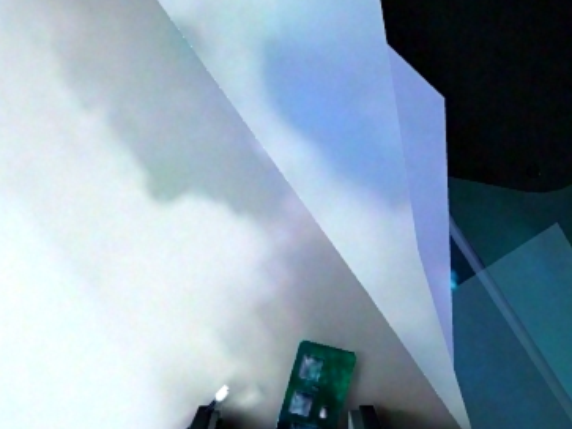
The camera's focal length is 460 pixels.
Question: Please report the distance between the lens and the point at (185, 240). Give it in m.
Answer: Approximately 0.137 meters.

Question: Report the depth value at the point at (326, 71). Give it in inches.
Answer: Approximately 5.0 inches.

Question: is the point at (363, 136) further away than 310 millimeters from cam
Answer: No.

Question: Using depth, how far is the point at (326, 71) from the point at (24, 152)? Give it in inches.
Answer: Approximately 3.5 inches.

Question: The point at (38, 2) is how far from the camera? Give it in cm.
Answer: Approximately 12.5 centimeters.

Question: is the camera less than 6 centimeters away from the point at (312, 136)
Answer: No.

